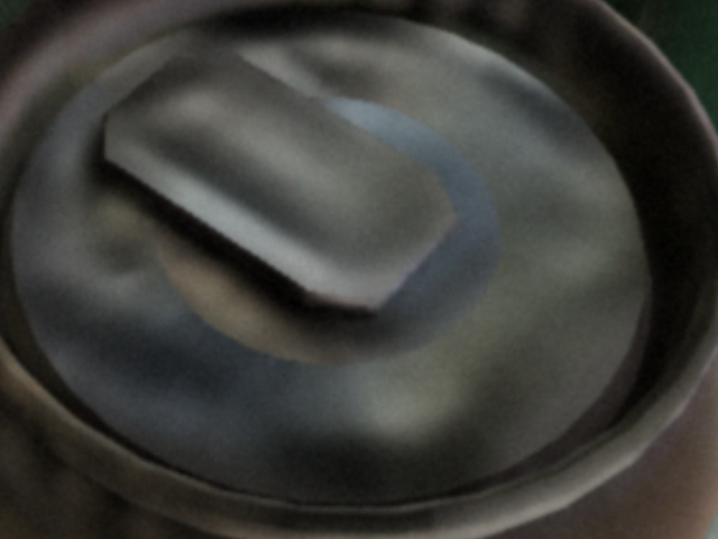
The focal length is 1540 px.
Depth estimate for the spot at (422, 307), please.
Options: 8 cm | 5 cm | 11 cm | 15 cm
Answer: 11 cm
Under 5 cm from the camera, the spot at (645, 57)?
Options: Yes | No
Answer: No
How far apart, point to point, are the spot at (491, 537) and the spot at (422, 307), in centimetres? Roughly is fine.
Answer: 2 cm
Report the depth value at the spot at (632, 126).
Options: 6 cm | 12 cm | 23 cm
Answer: 12 cm
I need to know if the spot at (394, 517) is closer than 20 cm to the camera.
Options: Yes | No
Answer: Yes
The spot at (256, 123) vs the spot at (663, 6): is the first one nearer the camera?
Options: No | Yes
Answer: Yes
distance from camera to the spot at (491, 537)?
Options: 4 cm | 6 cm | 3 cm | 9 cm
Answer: 9 cm
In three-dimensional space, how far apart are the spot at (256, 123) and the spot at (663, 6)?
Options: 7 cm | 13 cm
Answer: 13 cm
